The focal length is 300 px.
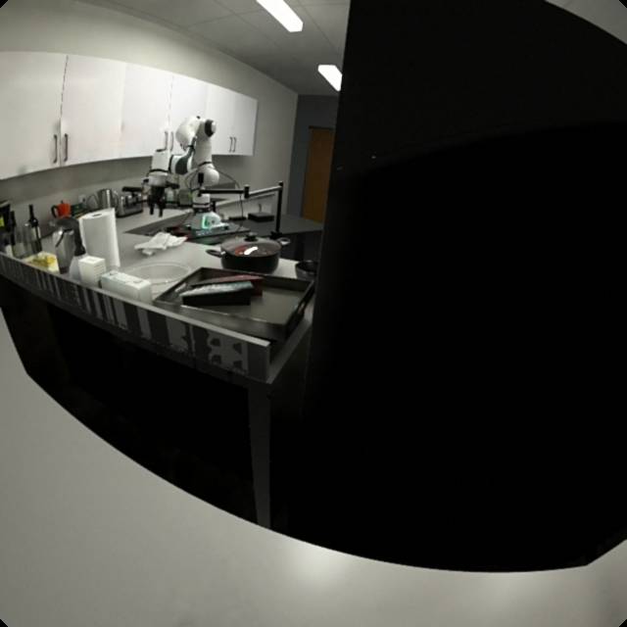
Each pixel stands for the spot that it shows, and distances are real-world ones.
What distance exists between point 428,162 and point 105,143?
2.25 metres

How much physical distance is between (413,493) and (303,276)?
777mm

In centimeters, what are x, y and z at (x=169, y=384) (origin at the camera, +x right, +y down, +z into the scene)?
(-55.5, 27.5, 105.5)

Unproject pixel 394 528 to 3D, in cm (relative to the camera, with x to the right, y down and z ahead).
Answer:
(28.5, 75.8, 84.9)

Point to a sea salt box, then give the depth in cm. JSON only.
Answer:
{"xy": [93, 271], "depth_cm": 74.4}

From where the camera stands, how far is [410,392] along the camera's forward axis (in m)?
0.56

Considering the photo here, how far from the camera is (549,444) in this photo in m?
0.52

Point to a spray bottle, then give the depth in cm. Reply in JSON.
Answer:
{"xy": [80, 252], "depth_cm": 80.0}

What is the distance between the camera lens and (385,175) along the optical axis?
0.40 m

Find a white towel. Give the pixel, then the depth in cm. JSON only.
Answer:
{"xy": [163, 241], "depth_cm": 137.2}

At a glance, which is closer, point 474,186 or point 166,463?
point 474,186

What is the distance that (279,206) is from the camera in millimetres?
1851

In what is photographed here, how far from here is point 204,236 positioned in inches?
69.36

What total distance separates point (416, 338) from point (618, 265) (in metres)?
0.41

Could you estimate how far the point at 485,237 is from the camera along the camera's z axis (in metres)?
0.40

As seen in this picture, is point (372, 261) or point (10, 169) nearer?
point (372, 261)

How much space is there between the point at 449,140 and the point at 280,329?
1.687 feet

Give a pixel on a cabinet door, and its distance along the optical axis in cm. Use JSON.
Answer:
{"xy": [88, 131], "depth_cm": 136.8}

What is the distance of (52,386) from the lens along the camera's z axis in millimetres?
1538

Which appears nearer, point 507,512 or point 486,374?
point 486,374

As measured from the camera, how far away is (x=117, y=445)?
1320mm
